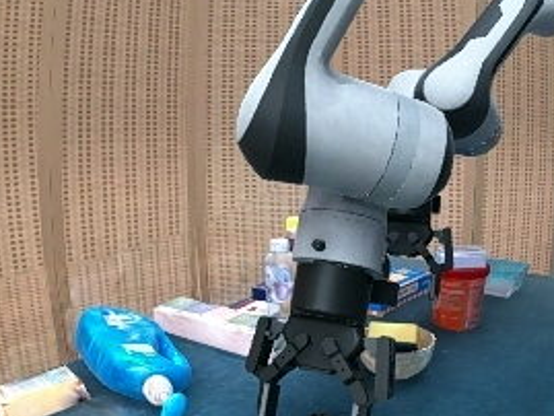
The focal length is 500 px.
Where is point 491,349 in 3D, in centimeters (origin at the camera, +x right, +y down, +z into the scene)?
(35.9, 24.0, 76.3)

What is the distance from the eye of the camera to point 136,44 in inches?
55.59

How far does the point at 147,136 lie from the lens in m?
1.46

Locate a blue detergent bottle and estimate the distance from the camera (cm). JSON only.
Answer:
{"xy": [116, 332], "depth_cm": 69.0}

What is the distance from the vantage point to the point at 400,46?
150.2cm

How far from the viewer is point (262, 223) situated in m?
1.63

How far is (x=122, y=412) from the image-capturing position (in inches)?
23.59

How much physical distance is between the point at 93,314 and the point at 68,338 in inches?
27.12

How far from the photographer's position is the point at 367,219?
0.45 meters

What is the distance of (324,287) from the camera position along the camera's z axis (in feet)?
1.44

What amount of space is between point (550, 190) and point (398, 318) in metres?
1.01

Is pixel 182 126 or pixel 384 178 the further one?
pixel 182 126

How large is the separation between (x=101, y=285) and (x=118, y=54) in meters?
0.67

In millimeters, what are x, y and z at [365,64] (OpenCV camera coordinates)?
(282, -468, 1559)

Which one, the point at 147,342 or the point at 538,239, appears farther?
the point at 538,239

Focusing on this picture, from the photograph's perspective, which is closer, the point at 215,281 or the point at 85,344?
the point at 85,344

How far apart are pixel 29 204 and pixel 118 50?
0.51m

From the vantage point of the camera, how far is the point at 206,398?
646mm
